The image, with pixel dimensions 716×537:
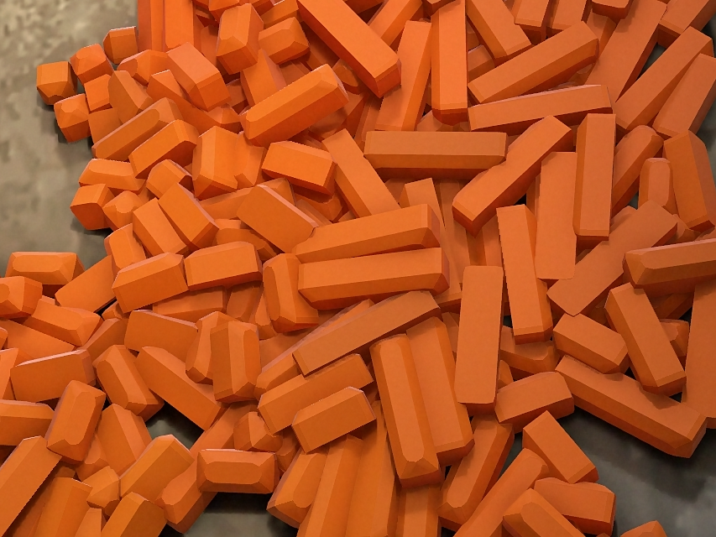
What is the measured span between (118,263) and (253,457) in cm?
5.2

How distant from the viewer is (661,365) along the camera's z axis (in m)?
0.276

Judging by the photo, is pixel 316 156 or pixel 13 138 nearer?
pixel 316 156

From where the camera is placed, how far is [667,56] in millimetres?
313

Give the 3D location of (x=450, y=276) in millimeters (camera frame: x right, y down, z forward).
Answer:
(17, 2, 291)

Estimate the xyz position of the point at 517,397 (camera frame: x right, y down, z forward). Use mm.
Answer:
(29, 23, 281)

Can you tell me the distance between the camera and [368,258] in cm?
29.1

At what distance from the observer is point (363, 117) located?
319 mm

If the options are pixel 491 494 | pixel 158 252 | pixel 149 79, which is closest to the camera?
pixel 491 494

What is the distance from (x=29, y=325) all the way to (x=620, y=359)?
0.116 m

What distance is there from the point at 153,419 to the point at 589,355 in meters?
0.085

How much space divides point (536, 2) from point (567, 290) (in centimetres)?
6.7

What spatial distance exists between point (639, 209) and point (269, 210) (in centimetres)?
7.1

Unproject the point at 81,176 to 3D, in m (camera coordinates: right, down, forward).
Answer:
(-0.058, -0.019, 0.320)

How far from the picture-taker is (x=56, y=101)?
33.8 cm

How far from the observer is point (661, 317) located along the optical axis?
0.940 ft

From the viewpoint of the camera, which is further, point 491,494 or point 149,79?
point 149,79

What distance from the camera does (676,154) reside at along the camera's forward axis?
0.988ft

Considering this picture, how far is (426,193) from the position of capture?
0.301m

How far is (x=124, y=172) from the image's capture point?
317 millimetres

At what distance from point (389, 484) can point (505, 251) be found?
1.99 inches

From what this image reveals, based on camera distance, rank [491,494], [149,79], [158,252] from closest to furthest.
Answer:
[491,494] < [158,252] < [149,79]

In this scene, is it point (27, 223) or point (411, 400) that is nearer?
point (411, 400)
